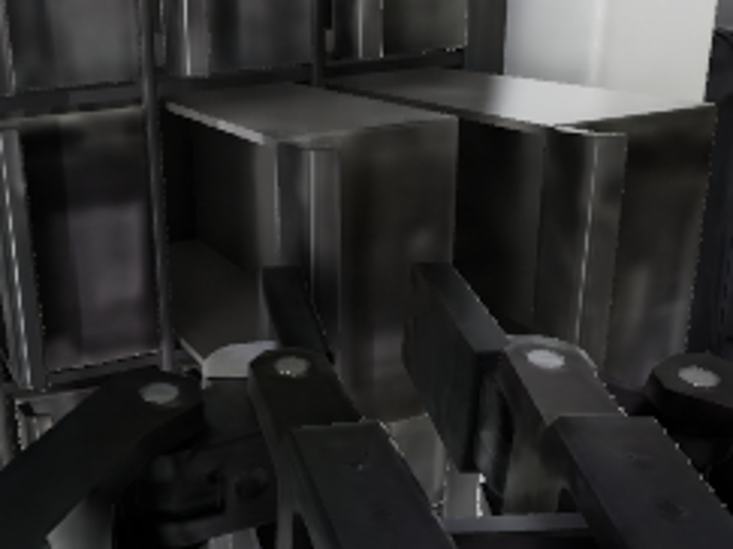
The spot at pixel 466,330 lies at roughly 0.148 m from the camera.
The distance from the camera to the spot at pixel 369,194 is 0.186 m.
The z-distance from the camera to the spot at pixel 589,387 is 0.128 m.
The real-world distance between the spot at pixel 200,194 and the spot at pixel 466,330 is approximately 0.194 m.
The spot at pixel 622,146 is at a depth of 0.175 m.
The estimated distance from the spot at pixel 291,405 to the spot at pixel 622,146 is 0.087 m.
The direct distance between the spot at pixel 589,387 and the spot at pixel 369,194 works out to 0.071 m.
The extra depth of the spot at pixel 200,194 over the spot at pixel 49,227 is 0.108 m.
